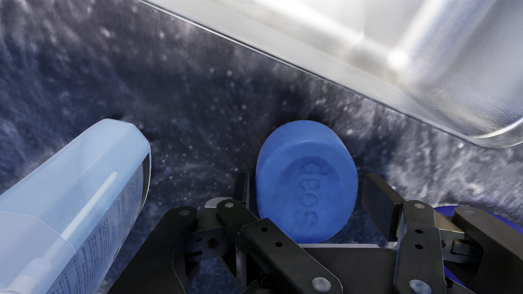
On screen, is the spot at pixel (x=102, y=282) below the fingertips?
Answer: yes
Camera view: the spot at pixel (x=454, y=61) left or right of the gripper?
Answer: right
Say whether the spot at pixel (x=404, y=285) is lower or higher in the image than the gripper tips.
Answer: lower
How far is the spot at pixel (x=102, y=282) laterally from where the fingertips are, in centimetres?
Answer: left: 15.9
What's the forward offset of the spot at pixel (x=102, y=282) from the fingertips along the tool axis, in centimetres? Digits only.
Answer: 2.5
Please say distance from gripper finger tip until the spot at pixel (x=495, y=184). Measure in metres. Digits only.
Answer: 0.130
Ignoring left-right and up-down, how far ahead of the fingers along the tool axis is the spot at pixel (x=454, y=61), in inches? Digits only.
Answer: 3.6
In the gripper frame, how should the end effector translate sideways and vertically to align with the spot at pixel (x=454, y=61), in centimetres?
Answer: right: 14.4, up: 7.5
